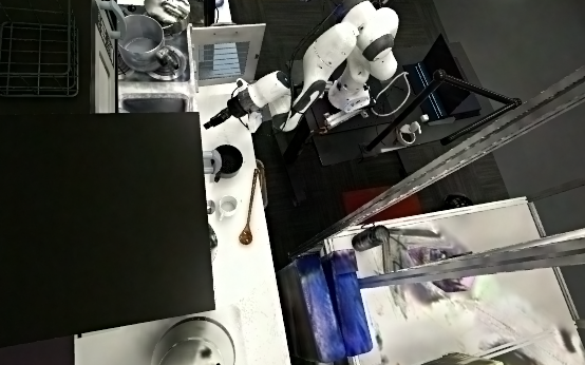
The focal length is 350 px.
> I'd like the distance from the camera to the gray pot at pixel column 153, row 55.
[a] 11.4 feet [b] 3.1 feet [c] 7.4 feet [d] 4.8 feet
[b]
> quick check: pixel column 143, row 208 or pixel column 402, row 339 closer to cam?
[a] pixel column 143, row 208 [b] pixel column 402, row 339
[a]
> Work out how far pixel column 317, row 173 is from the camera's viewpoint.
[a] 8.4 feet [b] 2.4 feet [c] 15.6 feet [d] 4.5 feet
[a]
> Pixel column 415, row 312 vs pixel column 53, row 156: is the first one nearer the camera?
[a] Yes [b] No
[b]
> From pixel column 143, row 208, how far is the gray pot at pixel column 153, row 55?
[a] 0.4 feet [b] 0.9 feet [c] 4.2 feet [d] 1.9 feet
[d]
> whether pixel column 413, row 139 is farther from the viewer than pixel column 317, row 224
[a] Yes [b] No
[b]
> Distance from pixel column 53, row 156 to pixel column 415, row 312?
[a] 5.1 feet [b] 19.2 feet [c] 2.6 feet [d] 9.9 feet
[a]
